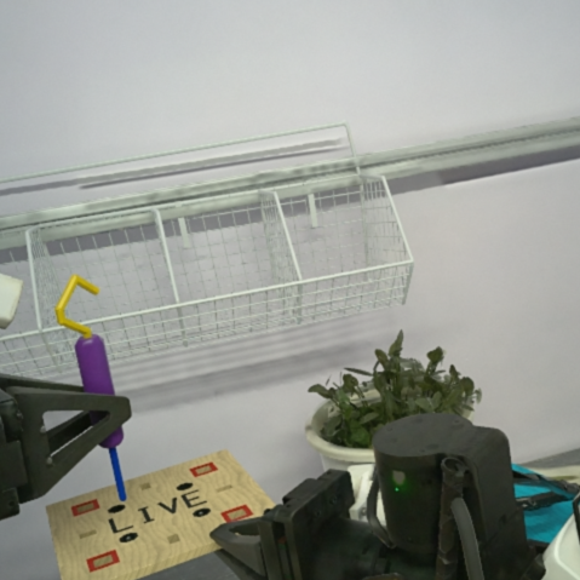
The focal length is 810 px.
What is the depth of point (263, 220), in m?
0.839
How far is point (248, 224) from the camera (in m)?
0.838
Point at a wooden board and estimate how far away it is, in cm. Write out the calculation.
Pixel: (199, 501)
Opposite edges: (55, 555), (260, 487)
Size in pixels = sqrt((260 - 55)**2 + (555 - 487)**2) = 216 px
Actual size ~ 15.2 cm
Distance from the camera = focal length * actual size / size in pixels = 810 * 15.2 / 216 = 57.0 cm
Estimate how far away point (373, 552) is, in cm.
47.3
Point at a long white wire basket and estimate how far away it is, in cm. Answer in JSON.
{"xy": [39, 225], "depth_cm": 77.5}
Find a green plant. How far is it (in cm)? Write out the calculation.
Pixel: (344, 421)
Opposite edges: (305, 431), (455, 368)
Size in pixels = sqrt((455 - 305)**2 + (431 - 368)**2) = 163 px
Actual size ~ 16.2 cm
Distance from the camera = focal length * actual size / size in pixels = 810 * 16.2 / 163 = 80.5 cm
